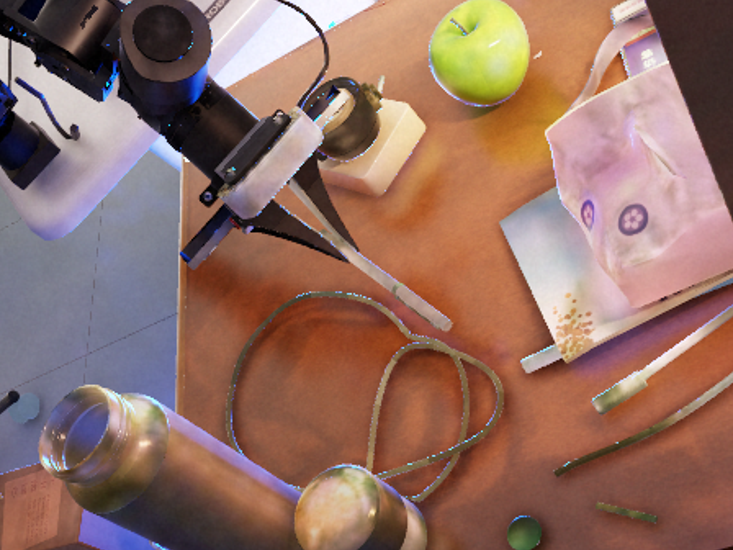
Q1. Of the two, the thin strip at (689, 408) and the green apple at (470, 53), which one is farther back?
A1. green apple

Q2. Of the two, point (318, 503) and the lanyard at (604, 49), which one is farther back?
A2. lanyard at (604, 49)

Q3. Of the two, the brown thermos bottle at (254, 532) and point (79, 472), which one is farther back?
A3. brown thermos bottle at (254, 532)

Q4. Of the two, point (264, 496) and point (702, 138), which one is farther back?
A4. point (264, 496)

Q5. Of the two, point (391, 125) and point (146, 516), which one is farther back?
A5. point (391, 125)

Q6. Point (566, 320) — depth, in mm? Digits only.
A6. 611

